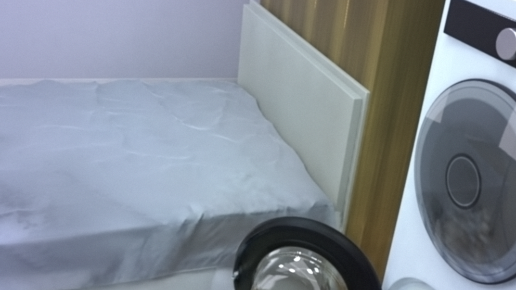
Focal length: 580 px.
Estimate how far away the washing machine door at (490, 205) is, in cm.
124.1
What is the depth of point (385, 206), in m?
2.359
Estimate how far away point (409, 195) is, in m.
1.582
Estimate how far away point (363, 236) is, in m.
2.392
